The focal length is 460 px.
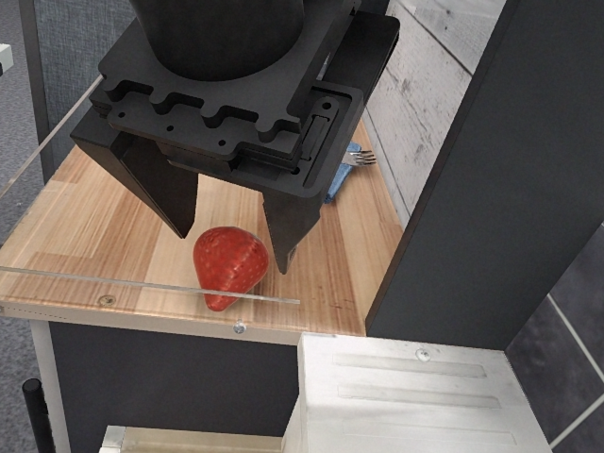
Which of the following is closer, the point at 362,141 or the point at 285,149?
the point at 285,149

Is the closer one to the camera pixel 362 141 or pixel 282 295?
pixel 282 295

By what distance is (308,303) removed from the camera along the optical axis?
264mm

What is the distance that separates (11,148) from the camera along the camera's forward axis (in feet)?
4.40

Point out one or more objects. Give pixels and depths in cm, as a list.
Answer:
- fork [352, 162]: 39.9 cm
- red strawberry [226, 258]: 23.0 cm

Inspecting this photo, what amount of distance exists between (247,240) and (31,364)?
2.603ft

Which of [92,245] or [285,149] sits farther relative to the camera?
[92,245]

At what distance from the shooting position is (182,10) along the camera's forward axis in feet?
0.43

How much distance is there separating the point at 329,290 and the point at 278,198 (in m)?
0.13

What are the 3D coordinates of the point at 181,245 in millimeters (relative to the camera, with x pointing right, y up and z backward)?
(-74, -12, -279)

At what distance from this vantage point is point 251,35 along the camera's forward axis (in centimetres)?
14.1

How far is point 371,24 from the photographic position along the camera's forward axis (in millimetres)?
194

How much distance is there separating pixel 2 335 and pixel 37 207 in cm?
74.4

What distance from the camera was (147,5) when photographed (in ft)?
0.44

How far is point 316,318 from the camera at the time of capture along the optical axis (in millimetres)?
256

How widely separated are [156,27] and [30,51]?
0.53 m

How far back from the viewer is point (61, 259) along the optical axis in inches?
9.84

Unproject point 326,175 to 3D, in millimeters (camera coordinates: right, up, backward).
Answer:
(8, 17, -152)
